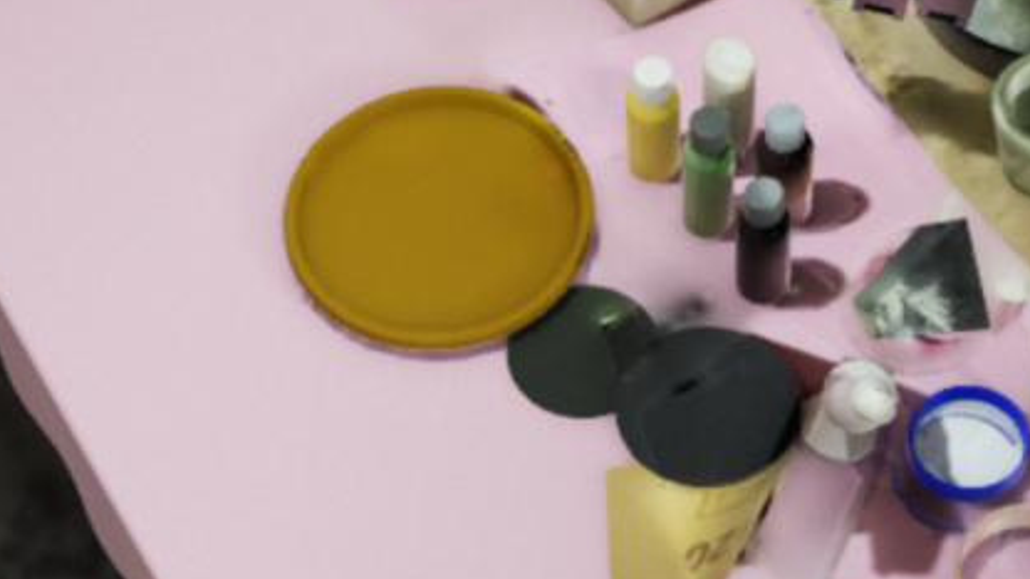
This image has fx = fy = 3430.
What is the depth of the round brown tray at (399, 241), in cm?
217.4
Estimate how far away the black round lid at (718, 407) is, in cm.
208.0
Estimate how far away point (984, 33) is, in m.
2.213
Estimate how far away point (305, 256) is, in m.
2.179
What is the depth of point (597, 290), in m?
2.154
